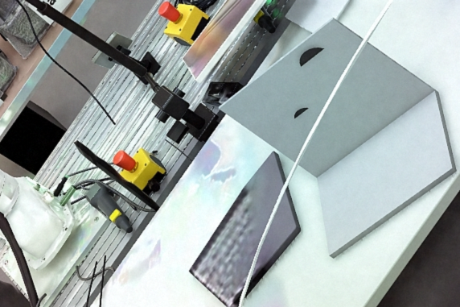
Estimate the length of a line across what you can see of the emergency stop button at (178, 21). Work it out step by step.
Physical size ≈ 8.5 cm
Endpoints: (168, 36), (191, 4)
Size in pixels = √((191 - 168)² + (36 - 4)²) = 39 px
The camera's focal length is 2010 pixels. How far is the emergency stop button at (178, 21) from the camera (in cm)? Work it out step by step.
Depth = focal length · physical size / size in pixels = 2010 · 8.5 / 39 = 438.1 cm
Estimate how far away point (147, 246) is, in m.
4.013
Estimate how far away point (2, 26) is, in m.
4.532
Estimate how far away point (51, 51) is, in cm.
453.1
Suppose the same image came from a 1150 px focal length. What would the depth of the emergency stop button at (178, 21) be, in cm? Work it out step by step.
Depth = focal length · physical size / size in pixels = 1150 · 8.5 / 39 = 250.6 cm
